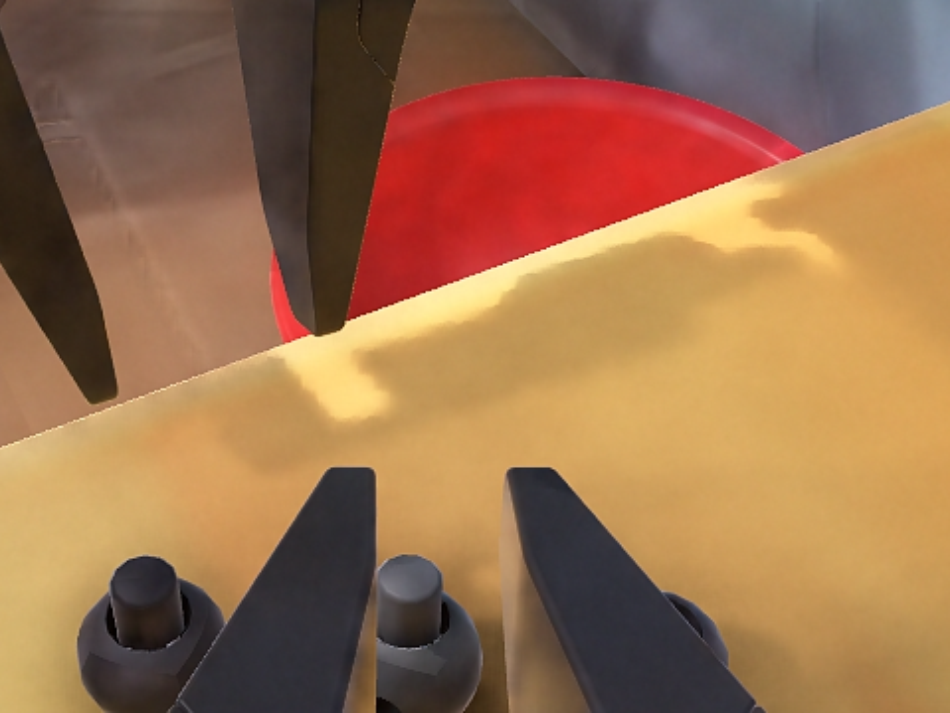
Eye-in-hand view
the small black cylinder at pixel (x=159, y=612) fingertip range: 47 millimeters
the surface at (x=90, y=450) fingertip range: 90 millimeters
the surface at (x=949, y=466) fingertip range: 109 millimeters
